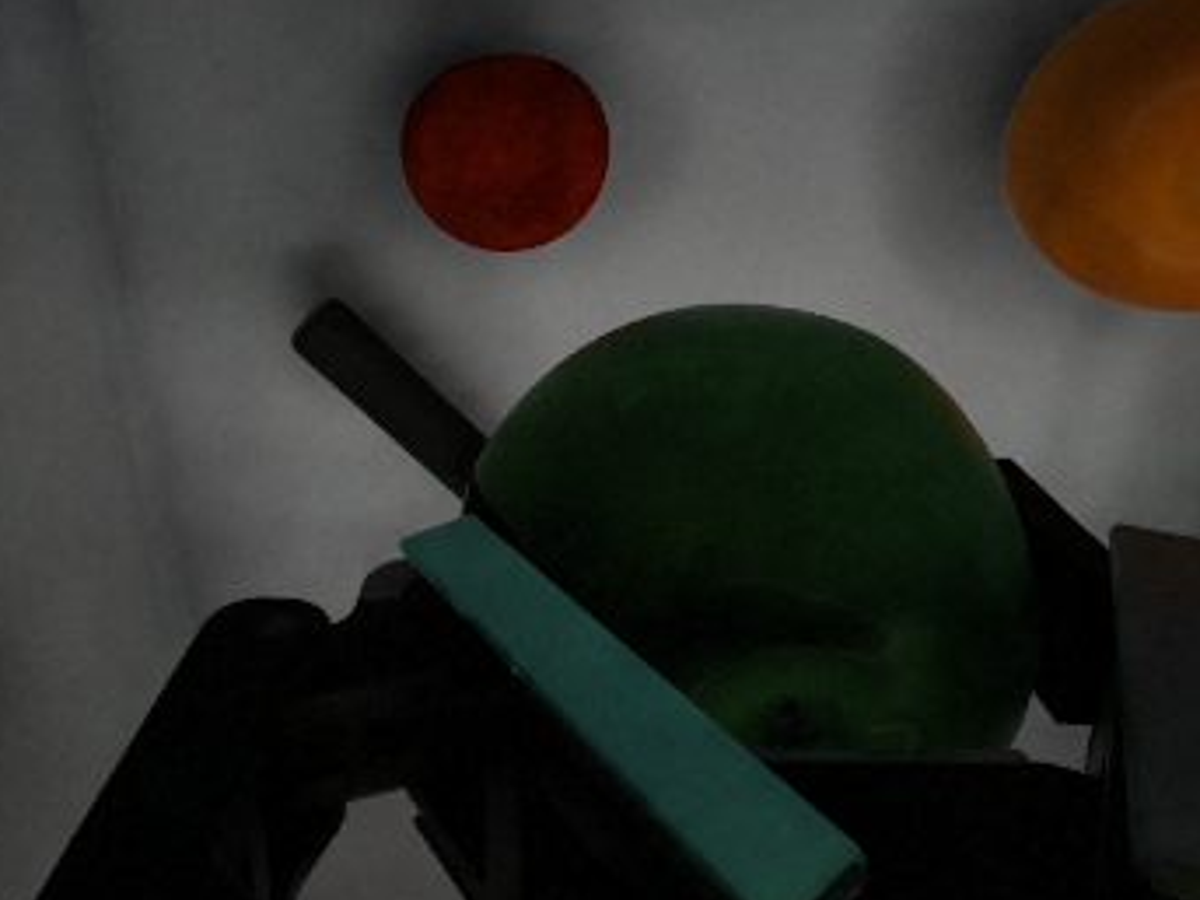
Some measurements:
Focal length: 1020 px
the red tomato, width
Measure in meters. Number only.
0.048
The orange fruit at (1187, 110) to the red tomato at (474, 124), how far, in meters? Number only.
0.145
